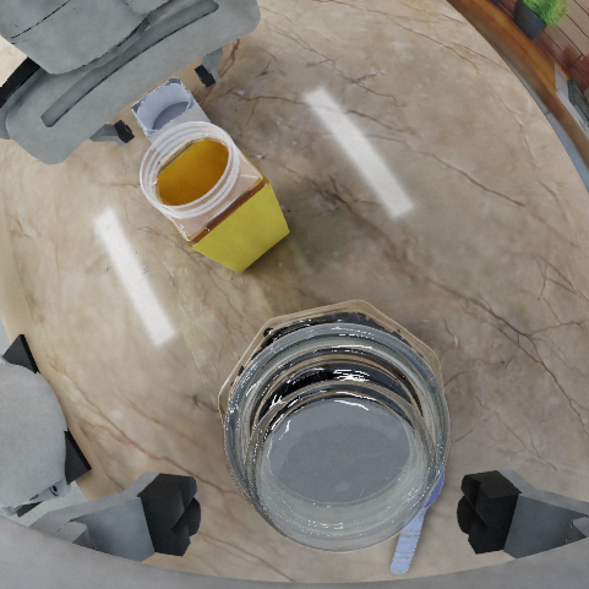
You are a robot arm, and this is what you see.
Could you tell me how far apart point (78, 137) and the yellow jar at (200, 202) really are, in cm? It comes to 16.5 cm.
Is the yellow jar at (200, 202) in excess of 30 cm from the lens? No.
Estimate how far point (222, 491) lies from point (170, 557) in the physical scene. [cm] I'd say 12.0 cm.
